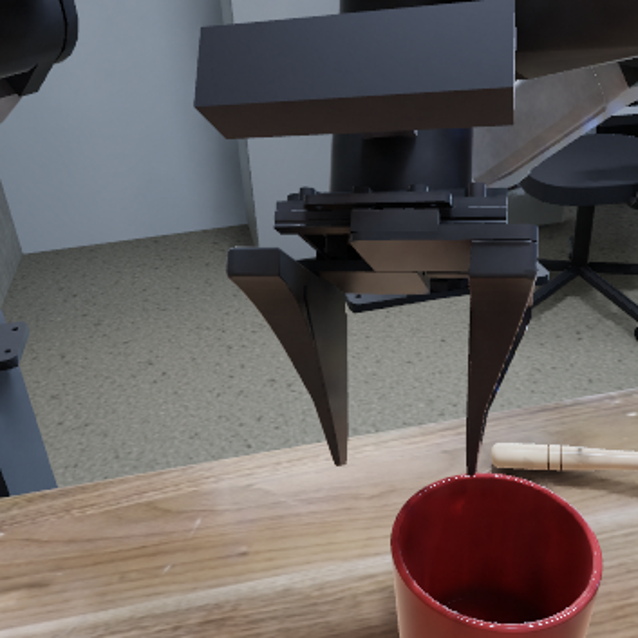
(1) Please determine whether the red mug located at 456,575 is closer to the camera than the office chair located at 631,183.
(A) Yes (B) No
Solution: A
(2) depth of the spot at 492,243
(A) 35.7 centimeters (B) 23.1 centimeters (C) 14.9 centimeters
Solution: B
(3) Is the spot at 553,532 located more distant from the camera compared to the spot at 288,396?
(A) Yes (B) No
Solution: B
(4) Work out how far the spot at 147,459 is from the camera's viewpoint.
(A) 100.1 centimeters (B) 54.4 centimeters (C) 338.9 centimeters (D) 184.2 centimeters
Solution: D
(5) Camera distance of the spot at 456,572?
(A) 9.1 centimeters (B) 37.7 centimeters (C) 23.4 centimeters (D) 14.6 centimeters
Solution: B
